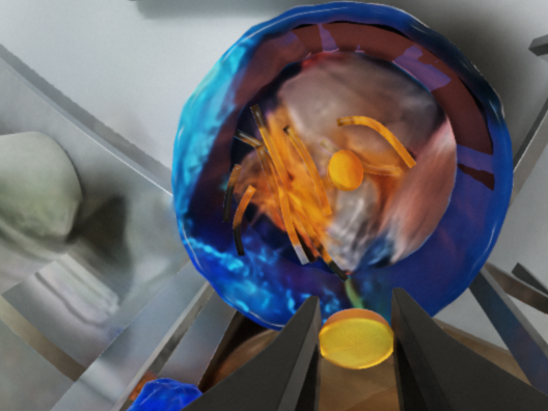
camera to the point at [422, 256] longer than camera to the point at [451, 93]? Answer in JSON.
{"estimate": true}

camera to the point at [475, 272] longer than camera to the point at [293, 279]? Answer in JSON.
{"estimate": false}

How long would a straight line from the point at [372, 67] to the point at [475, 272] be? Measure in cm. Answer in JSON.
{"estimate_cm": 27.6}

